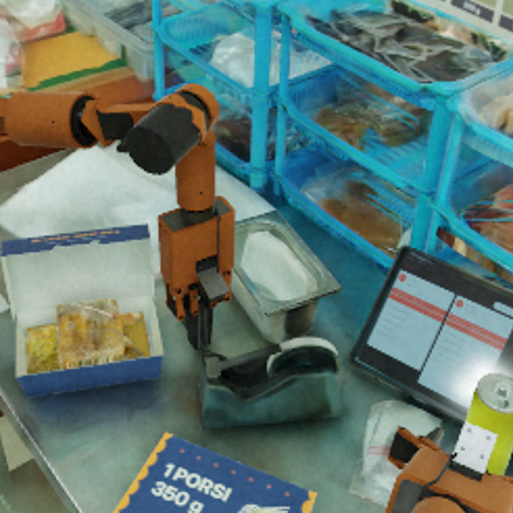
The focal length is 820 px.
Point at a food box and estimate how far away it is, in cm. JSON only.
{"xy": [119, 261], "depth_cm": 100.6}
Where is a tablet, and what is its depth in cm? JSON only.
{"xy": [420, 338], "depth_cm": 97.4}
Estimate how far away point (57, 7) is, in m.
1.74
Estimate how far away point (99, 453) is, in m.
0.91
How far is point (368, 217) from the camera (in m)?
1.23
